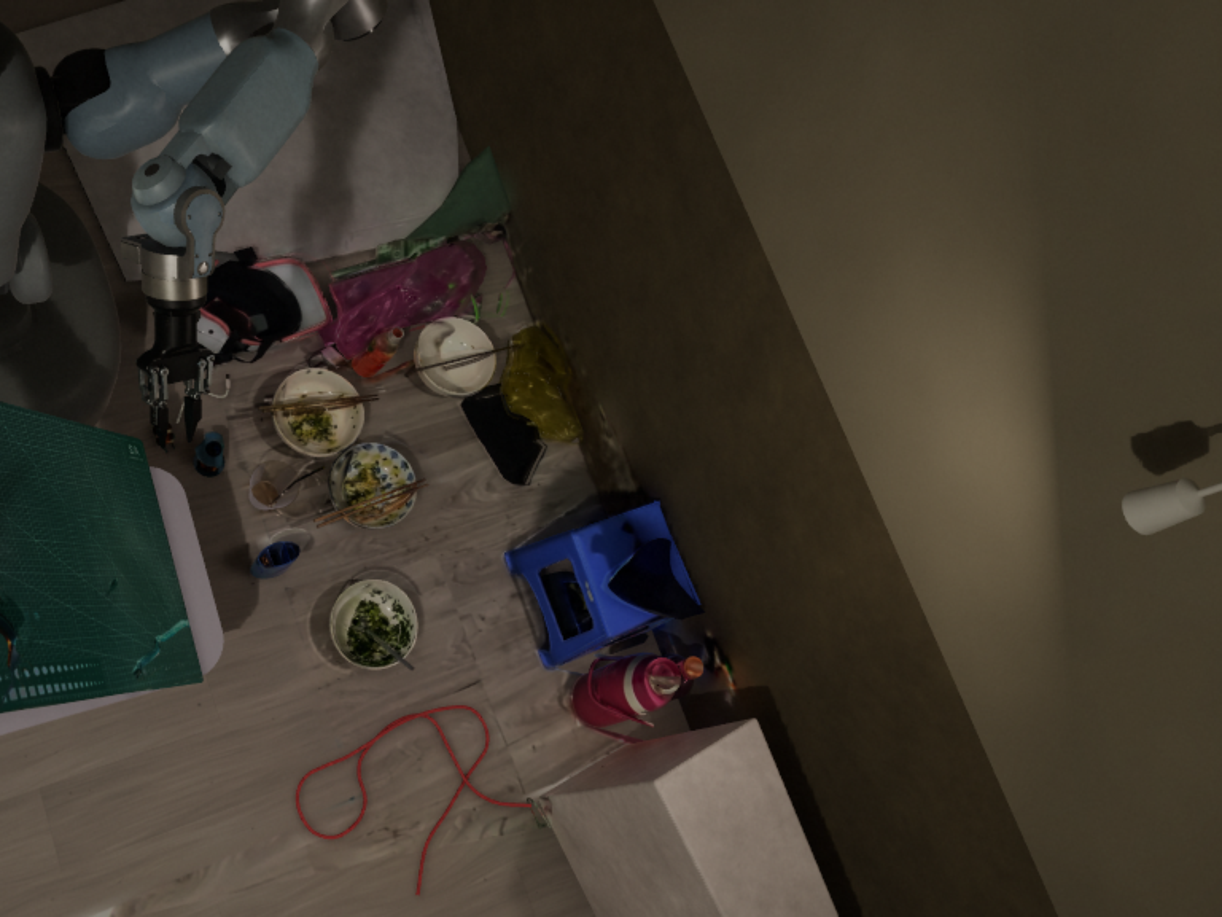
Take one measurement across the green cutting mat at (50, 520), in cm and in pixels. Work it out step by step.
Physical size ≈ 42.9 cm
Endpoints: (21, 407), (97, 697)
Size in pixels = √((97 - 21)² + (697 - 407)²) = 300 px
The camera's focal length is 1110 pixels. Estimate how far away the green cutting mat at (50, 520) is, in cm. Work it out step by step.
Depth = focal length · physical size / size in pixels = 1110 · 42.9 / 300 = 158.7 cm
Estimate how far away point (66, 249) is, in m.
2.052
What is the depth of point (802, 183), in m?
1.805
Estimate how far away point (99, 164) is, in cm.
242.6
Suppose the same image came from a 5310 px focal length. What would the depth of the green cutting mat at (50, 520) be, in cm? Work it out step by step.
Depth = focal length · physical size / size in pixels = 5310 · 42.9 / 300 = 759.3 cm
